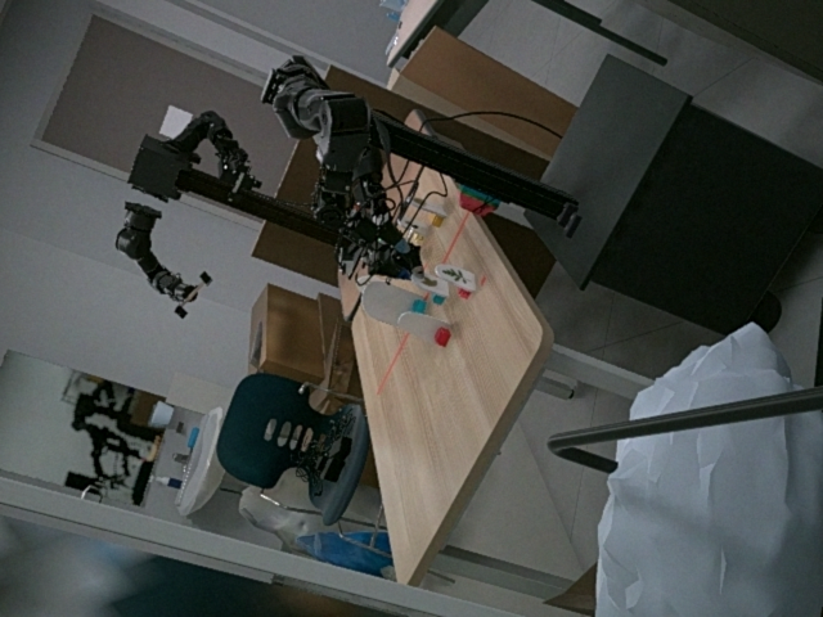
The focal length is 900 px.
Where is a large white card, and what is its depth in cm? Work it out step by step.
Position in the image: (382, 310)
Endpoints: (386, 323), (398, 286)
Size in pixels = sqrt((398 - 386)**2 + (323 - 286)**2) = 39 px
Physical size ~ 9.6 cm
Depth = focal length * physical size / size in pixels = 900 * 9.6 / 39 = 221.5 cm
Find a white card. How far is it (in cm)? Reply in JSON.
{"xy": [434, 282], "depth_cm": 201.5}
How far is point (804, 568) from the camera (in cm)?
104.8
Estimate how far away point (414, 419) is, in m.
1.994
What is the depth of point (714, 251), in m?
2.004
